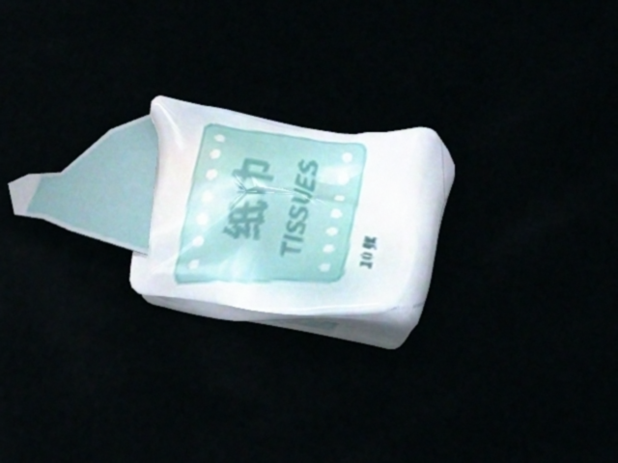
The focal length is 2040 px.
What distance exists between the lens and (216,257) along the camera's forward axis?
486 millimetres

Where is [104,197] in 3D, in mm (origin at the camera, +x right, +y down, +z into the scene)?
(-50, -8, 500)

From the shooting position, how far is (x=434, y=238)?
1.626ft

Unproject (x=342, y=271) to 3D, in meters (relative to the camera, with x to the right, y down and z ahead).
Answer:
(0.008, 0.009, 0.477)

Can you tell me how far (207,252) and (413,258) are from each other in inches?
1.95

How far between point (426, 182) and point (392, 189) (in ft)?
0.033

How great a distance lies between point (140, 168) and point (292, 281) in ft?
0.175

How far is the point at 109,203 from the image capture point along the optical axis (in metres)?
0.499

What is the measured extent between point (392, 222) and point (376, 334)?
0.027 m

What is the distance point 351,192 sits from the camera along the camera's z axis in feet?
1.620

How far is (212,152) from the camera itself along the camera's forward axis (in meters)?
0.497

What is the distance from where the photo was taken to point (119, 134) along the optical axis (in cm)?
51.0

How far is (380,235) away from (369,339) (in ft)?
0.085

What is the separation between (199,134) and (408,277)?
65mm

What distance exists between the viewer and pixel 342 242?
483 mm

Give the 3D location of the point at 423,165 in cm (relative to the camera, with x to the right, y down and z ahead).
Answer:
(2.8, -1.6, 49.7)

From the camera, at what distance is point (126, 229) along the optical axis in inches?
19.48

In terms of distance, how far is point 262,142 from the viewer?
501 millimetres
